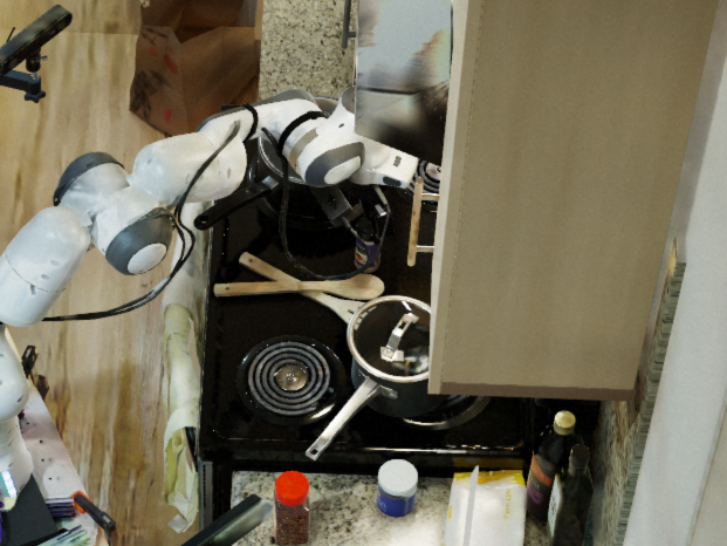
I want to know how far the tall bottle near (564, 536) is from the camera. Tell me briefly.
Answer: 4.3m, roughly.
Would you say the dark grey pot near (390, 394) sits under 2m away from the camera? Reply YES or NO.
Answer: NO
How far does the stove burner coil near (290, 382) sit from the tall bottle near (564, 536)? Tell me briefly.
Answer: Estimated: 0.5m.
